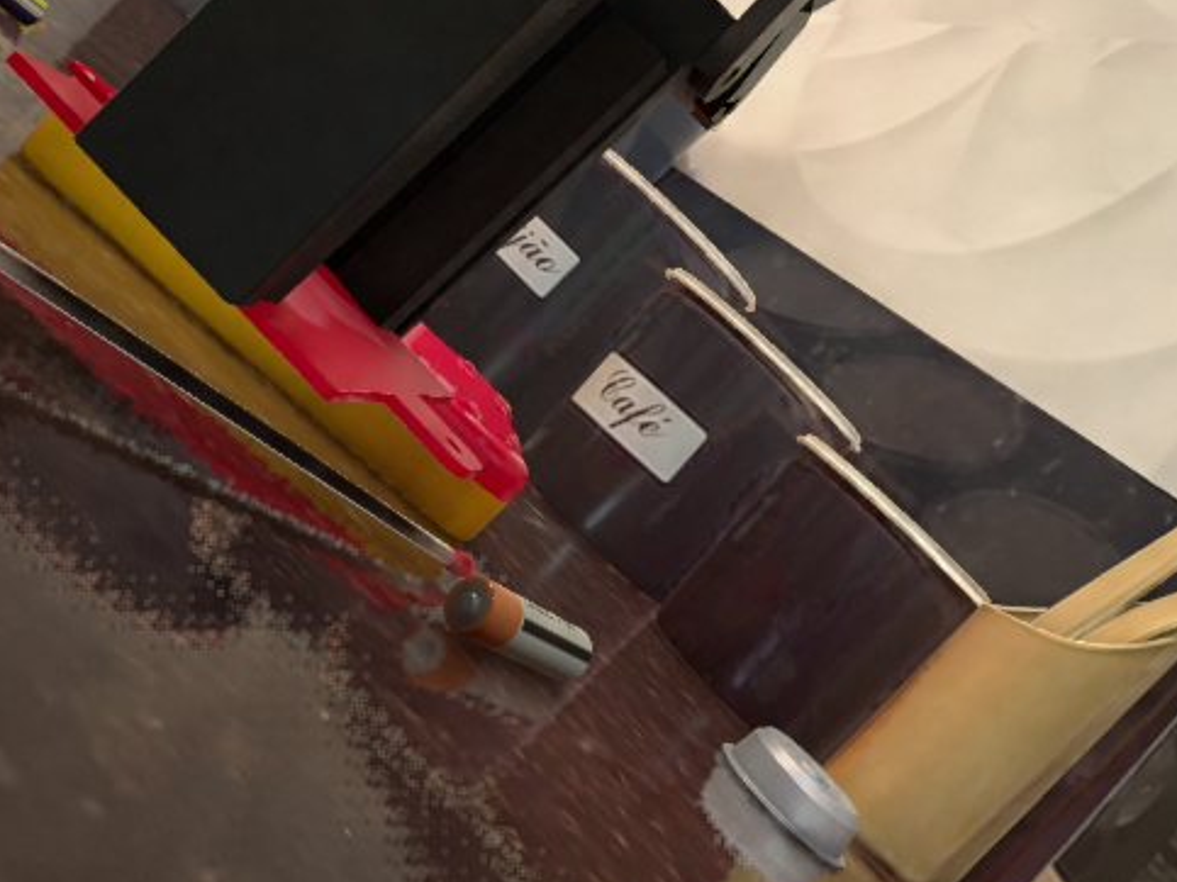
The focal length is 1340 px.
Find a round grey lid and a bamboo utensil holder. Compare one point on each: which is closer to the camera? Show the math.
Round grey lid: pixel (783, 776), depth ≈ 43.1 cm
Bamboo utensil holder: pixel (936, 773), depth ≈ 50.7 cm
Compare the depths: 43.1 < 50.7
Answer: round grey lid
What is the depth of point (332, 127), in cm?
12.7
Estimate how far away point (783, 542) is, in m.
0.551
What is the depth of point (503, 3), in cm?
12.6
